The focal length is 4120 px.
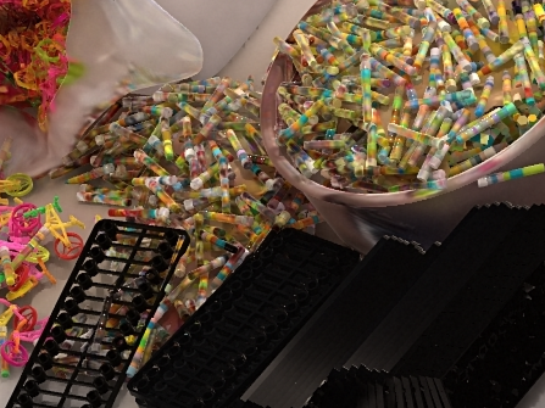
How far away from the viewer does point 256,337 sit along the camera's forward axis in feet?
12.115

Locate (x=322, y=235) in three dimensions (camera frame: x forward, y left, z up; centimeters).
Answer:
(382.6, -4.6, -2.9)

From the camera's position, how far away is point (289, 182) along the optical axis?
12.213 feet

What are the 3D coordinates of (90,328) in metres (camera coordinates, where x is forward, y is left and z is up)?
(3.795, 0.167, -0.114)

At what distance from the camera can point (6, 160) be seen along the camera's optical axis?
4051 millimetres

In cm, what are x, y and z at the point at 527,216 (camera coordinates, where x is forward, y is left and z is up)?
(360.4, -22.2, -1.1)

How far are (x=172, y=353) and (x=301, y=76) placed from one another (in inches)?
11.17

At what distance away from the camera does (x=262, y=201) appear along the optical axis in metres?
3.841

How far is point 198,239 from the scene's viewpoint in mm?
3812

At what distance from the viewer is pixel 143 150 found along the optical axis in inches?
154.80

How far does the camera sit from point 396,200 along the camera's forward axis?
3.641 metres

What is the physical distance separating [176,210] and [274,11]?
0.328 metres

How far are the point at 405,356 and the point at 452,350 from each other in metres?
0.044

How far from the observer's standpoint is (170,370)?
145.95 inches

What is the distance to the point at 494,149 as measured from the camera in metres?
3.641
